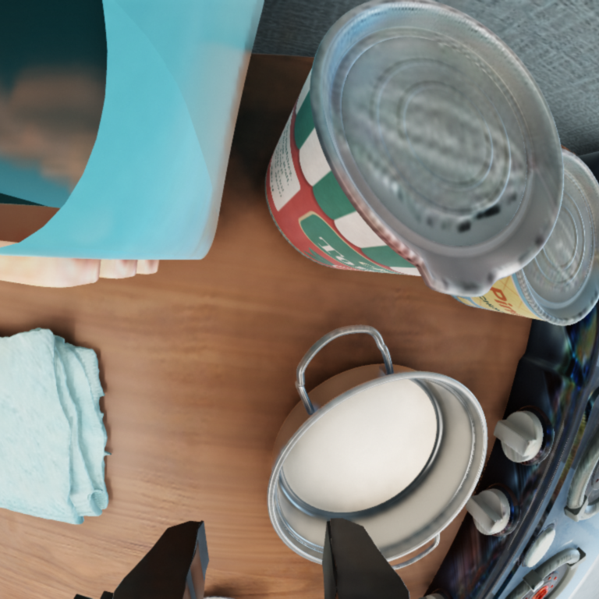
How far forward along the gripper's axis does the light blue napkin seen at (47,448) sit relative to the gripper's fingertips? Give it in meters. -> 0.028 m.
Which direction along each gripper axis, and how far, to get the fingertips on the surface at (430,339)? Give it in meters. -> Right 0.075 m; up 0.055 m; forward 0.065 m.
Is the silver metal bowl seen at (411,481) positioned to the left or right of the gripper in this frame? -> Right.
Quick one: in the hand's frame, is the light blue napkin seen at (47,448) up or down from the tool line, and how far? Give it in meters. -> Up 0.012 m.
What is the fingertip distance to the surface at (78,476)? Give it in meters. -> 0.093 m.
Is the light blue napkin seen at (47,448) left or right of the gripper, and by how much? Give it in meters. -> Left 0.100 m.
